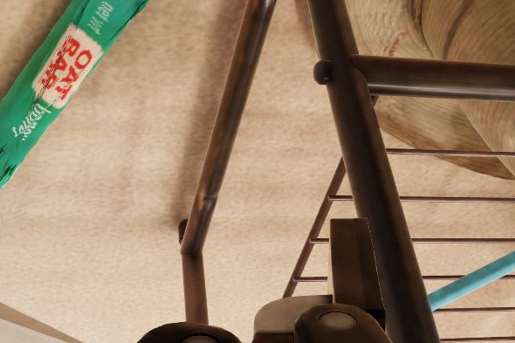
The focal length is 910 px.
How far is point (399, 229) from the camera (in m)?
0.265
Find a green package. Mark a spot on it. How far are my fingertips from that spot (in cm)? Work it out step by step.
Where the fingertips would meet: pixel (468, 267), depth: about 17.0 cm
Green package: pixel (15, 137), depth: about 49.2 cm
Ahead = object depth - fingertip depth = 49.2 - 17.0 = 32.2 cm
Right of the fingertips: about -18.5 cm
Down from the fingertips: about -0.2 cm
Total distance = sqrt(ahead^2 + right^2 + down^2) = sqrt(32.2^2 + (-18.5)^2 + (-0.2)^2) = 37.1 cm
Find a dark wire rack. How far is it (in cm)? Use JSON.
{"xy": [347, 97], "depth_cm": 30.1}
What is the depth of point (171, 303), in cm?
67.5
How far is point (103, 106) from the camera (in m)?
0.514
